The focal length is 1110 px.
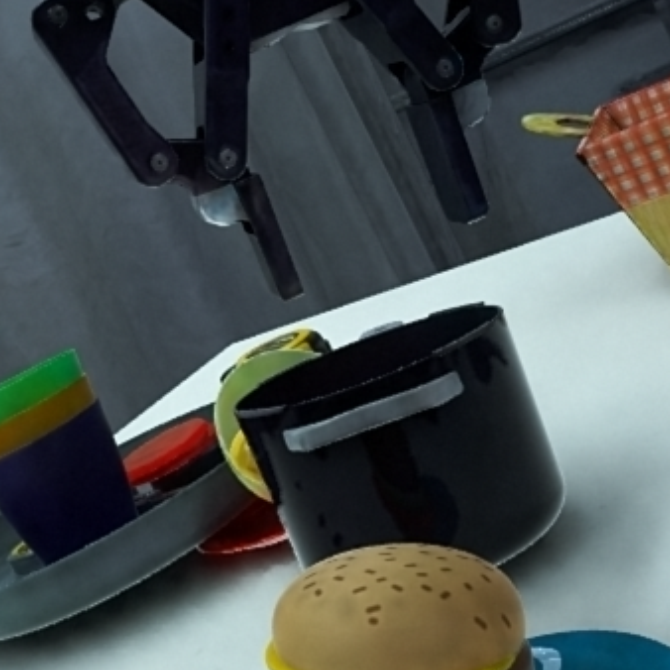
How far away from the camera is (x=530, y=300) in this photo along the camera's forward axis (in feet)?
2.635

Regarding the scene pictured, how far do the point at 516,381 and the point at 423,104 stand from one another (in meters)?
0.138

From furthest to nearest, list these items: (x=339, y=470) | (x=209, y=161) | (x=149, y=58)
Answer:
1. (x=149, y=58)
2. (x=339, y=470)
3. (x=209, y=161)

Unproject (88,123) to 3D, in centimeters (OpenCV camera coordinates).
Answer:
(-39.6, -34.0, 173.5)

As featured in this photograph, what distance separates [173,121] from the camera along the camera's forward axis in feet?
6.281

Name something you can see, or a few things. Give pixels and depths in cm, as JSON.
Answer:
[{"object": "black pot", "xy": [460, 480], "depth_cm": 40.2}]

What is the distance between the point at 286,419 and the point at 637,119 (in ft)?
1.628

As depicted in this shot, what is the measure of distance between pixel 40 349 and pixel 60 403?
0.990m

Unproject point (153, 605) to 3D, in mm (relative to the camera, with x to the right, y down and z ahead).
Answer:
(-89, 131, 545)

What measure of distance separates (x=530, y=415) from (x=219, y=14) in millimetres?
205

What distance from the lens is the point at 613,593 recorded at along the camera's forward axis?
15.21 inches

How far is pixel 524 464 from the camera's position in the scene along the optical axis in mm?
417

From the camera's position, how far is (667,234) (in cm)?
67.2

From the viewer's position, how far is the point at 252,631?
471 millimetres

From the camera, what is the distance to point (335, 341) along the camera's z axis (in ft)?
3.114

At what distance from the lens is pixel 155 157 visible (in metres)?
0.297

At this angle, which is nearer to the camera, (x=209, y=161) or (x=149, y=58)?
(x=209, y=161)

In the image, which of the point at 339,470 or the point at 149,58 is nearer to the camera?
the point at 339,470
